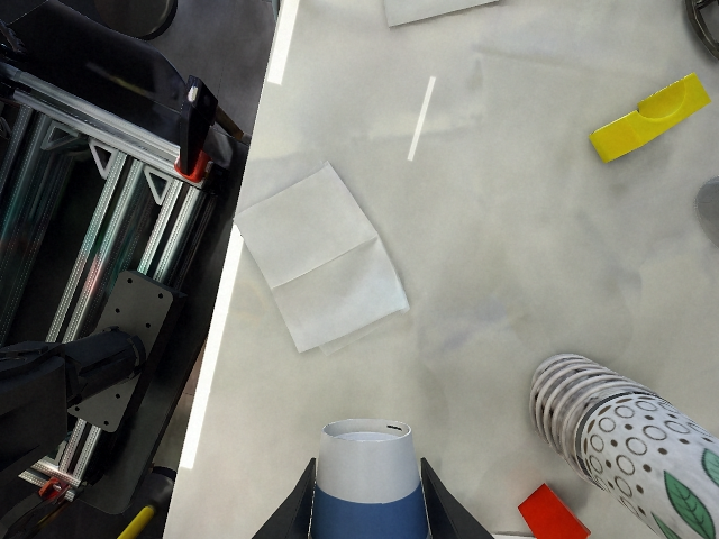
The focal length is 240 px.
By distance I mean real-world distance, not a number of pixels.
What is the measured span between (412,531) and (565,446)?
0.159 m

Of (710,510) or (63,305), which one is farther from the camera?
(63,305)

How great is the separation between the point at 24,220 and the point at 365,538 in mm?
524

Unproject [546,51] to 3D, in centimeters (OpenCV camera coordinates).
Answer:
(17.3, -20.2, 21.7)

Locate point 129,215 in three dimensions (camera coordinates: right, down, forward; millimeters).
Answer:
(-296, -70, 303)

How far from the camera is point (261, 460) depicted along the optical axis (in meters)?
0.255

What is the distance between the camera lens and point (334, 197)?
22.6cm

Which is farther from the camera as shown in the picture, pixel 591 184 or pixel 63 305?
pixel 63 305

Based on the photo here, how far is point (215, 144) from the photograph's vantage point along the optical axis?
32.3 centimetres

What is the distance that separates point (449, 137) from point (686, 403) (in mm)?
361

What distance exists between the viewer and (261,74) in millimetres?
1043

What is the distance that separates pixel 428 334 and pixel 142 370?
34.3 cm

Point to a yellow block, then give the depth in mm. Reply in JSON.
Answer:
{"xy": [685, 98], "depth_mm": 187}

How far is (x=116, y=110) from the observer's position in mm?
322

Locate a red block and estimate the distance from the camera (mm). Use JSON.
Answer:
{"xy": [540, 514], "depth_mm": 235}

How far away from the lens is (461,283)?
0.772 ft

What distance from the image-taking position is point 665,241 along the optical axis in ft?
0.746

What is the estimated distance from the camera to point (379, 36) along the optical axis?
0.219 m

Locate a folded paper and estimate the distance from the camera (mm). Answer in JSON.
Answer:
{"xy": [303, 262], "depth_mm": 232}

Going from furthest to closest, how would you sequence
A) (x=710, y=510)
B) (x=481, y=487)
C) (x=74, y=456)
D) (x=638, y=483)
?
1. (x=74, y=456)
2. (x=481, y=487)
3. (x=638, y=483)
4. (x=710, y=510)
